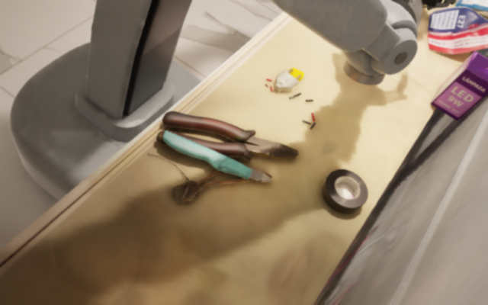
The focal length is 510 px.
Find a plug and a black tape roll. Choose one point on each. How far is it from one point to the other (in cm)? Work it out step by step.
Plug: at (287, 80), depth ≈ 85.6 cm
Black tape roll: at (341, 182), depth ≈ 77.0 cm
Offset across the image ≈ 18.4 cm
Depth offset = 85.6 − 77.0 = 8.6 cm
Distance = √(offset across the image² + depth offset²) = √(18.4² + 8.6²) = 20.3 cm
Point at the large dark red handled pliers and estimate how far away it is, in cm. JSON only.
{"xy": [255, 146], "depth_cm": 76.4}
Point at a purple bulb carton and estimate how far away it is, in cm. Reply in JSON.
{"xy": [457, 90], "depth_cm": 86.7}
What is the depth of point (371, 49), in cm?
59.8
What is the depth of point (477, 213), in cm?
50.3
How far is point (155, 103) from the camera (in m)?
1.41
